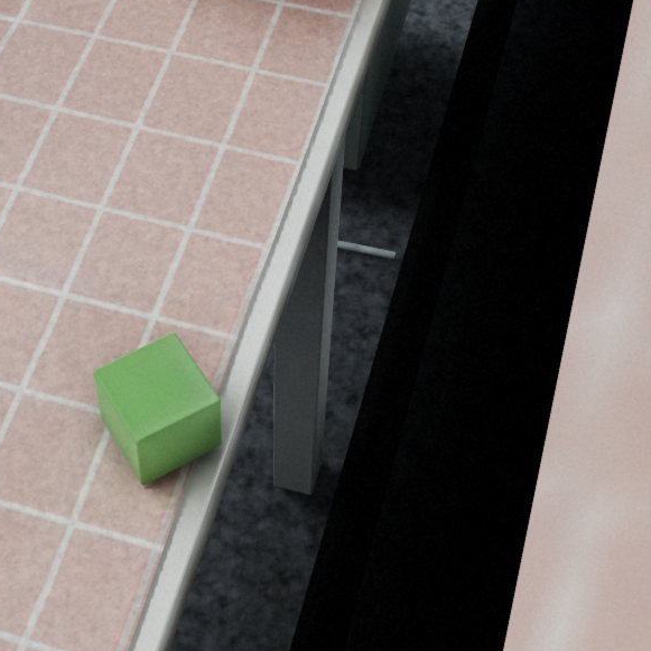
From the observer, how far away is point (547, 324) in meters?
1.428

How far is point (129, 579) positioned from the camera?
464 millimetres

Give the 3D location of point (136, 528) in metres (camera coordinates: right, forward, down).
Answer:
(-0.069, 0.475, 0.074)

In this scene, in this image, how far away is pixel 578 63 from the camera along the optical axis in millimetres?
1641

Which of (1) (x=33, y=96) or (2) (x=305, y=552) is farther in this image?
(2) (x=305, y=552)

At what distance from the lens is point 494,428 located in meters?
1.356

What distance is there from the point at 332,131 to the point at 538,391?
841 millimetres

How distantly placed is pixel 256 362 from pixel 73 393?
0.237 ft

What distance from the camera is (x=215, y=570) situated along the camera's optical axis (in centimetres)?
125.9

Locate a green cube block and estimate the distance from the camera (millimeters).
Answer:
(166,430), 461 millimeters

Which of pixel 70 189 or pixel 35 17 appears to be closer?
pixel 70 189

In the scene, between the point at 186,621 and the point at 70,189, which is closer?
the point at 70,189

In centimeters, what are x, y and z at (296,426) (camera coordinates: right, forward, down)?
(-2.7, 119.7, 9.1)

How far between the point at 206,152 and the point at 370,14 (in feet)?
0.376

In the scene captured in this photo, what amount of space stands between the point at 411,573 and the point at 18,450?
823 millimetres

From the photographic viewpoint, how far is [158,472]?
1.580 feet

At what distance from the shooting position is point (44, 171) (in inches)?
22.22

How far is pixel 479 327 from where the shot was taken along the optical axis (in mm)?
1423
